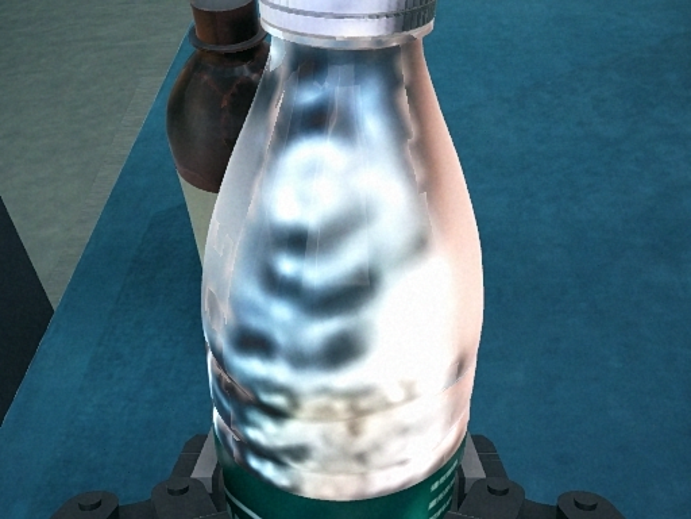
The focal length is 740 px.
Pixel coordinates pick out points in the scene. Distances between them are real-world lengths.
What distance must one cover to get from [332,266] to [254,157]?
26 mm

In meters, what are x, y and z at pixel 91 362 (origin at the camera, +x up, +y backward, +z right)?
(-0.056, -0.401, -0.138)

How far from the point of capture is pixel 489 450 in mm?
197

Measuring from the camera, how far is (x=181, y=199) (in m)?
0.500

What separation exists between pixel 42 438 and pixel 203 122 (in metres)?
0.186

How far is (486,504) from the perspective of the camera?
16.2 cm

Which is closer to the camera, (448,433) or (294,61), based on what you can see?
(294,61)

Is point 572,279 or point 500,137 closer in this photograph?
point 572,279

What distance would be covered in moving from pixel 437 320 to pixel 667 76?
52.8cm

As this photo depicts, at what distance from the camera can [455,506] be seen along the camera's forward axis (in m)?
0.180

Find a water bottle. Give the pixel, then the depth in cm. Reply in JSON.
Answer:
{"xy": [334, 414], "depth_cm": 14.7}

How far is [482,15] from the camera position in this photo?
67.7 cm

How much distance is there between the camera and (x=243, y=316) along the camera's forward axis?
145 millimetres

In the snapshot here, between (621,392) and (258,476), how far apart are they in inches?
10.30

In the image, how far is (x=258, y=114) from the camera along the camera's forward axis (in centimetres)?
13.9

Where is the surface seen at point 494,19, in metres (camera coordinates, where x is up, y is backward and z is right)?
(0.218, -0.670, 0.136)

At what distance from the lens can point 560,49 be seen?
2.054 feet

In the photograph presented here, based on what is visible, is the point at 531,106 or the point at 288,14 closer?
the point at 288,14
